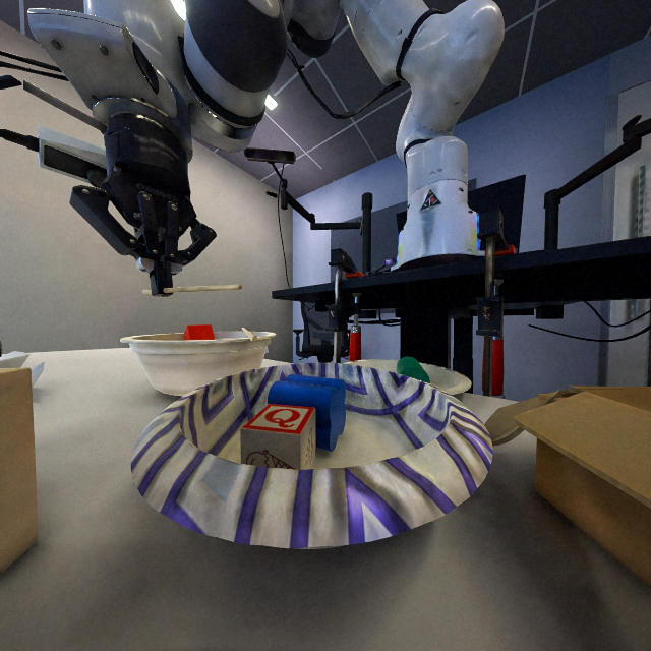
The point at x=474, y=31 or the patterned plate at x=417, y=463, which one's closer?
the patterned plate at x=417, y=463
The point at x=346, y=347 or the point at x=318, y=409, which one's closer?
the point at x=318, y=409
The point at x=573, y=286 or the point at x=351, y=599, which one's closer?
the point at x=351, y=599
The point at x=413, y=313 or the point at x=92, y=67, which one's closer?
the point at x=92, y=67
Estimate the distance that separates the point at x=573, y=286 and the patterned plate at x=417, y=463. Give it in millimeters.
346 mm
